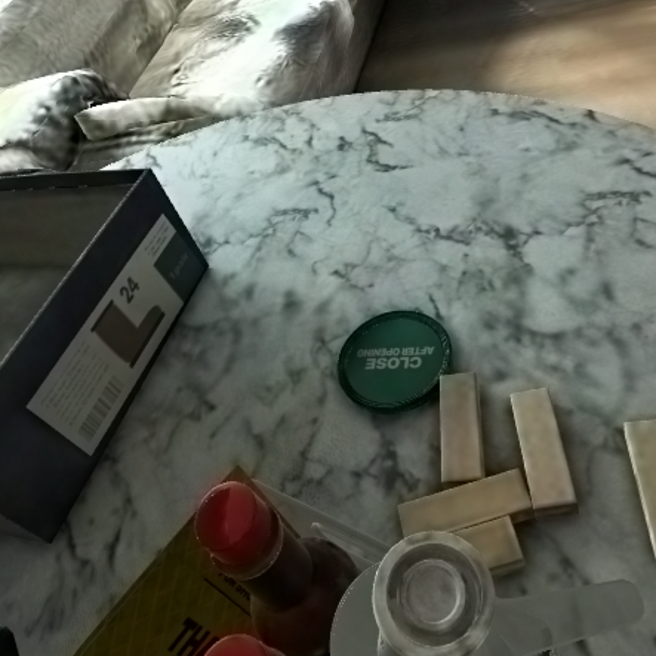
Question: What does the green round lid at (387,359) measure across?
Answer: 87 millimeters

